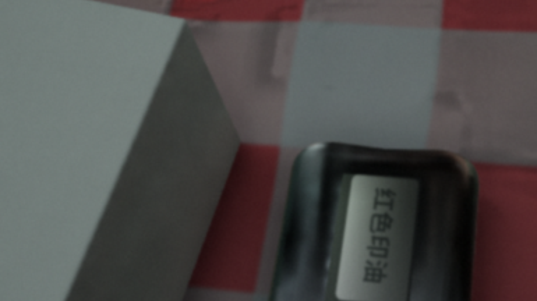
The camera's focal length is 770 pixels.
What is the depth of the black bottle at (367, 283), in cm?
16.9
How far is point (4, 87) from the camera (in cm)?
15.7
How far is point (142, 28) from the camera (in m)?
0.16
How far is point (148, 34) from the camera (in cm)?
16.0
